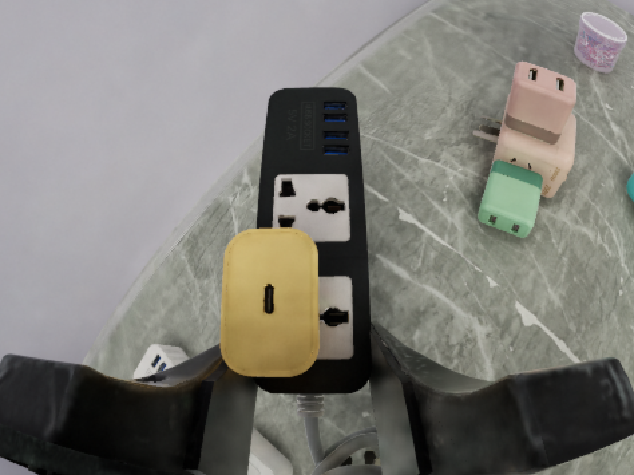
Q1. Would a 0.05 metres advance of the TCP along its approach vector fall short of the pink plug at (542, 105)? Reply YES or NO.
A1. YES

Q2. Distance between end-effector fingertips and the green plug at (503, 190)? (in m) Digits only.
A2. 0.162

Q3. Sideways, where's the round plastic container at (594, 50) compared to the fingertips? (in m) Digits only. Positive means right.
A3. 0.311

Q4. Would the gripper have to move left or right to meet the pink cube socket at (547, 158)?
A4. right

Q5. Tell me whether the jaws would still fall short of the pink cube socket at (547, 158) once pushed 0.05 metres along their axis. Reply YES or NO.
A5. YES

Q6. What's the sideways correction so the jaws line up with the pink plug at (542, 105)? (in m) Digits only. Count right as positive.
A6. 0.138

